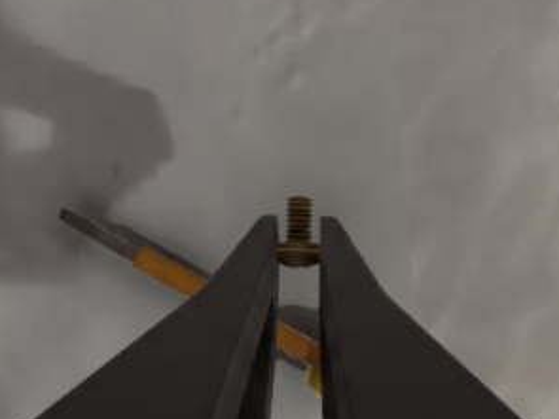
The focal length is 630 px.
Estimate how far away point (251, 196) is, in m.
0.164
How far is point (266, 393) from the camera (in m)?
0.102
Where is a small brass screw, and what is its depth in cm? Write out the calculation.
Position in the image: (304, 256)
Endpoints: (298, 195), (298, 267)
Apparent span = 267 − 195 = 72 px
Physical span ≈ 1.3 cm
Depth = focal length × physical span ÷ apparent span = 630 × 1.3 ÷ 72 = 11.4 cm
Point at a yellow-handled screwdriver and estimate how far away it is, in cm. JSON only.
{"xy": [150, 268], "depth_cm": 15.6}
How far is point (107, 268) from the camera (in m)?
0.169
